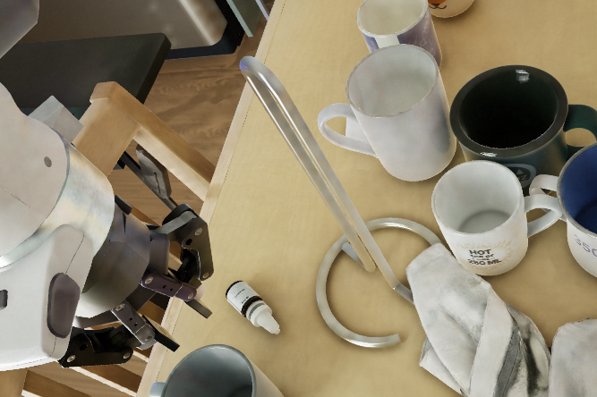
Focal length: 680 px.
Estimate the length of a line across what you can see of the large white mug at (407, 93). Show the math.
Physical size ≈ 11.8 cm
Edges: (374, 156), (429, 53)
Apparent size = √((429 - 374)² + (156 - 53)²) = 117 px
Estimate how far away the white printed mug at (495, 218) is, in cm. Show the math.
Physical size ≈ 10.1 cm
Edges: (445, 173), (527, 247)
Apparent size = √((527 - 445)² + (247 - 173)²) = 110 px
Distance = focal length × physical size / apparent size = 680 × 10.1 / 110 = 62.4 cm
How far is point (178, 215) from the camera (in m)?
0.485
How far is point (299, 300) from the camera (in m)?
0.678
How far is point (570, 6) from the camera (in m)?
0.768
